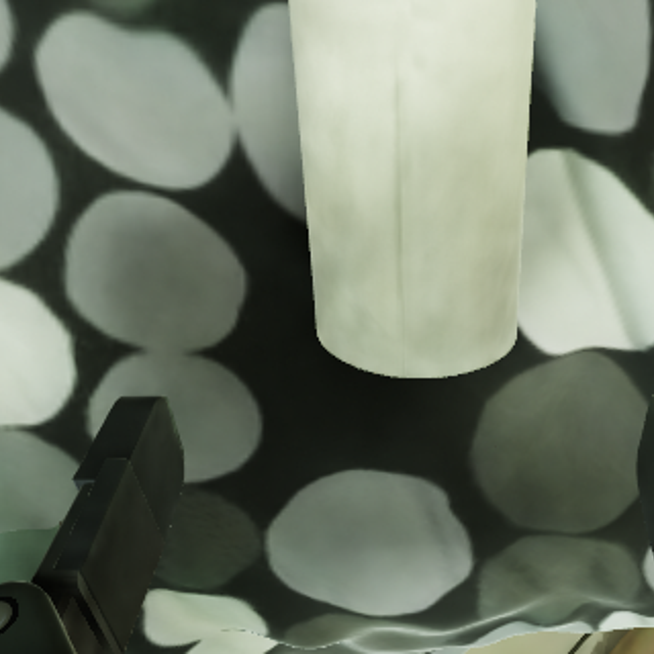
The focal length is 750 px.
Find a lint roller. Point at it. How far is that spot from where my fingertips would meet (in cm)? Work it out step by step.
Where the fingertips would meet: at (412, 378), depth ≈ 14.3 cm
Lint roller: at (424, 80), depth ≈ 16.9 cm
Forward = object depth − fingertip depth = 16.9 − 14.3 = 2.6 cm
Right of the fingertips ≈ 0.2 cm
Down from the fingertips ≈ -6.5 cm
Total distance = √(forward² + right² + down²) = √(2.6² + 0.2² + (-6.5)²) = 7.0 cm
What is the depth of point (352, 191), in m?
0.185
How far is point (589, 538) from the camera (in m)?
0.321
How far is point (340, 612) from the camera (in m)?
0.324
